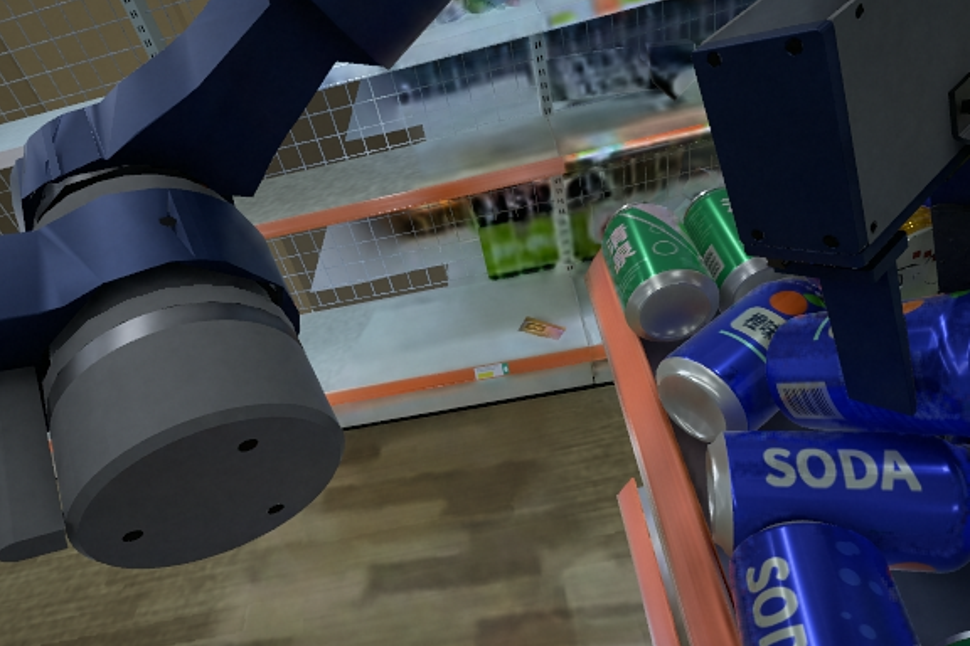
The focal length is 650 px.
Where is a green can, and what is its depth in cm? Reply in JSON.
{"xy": [655, 241], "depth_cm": 47.0}
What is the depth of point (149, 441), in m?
0.125
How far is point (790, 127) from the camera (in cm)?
20.5
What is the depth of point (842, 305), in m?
0.269
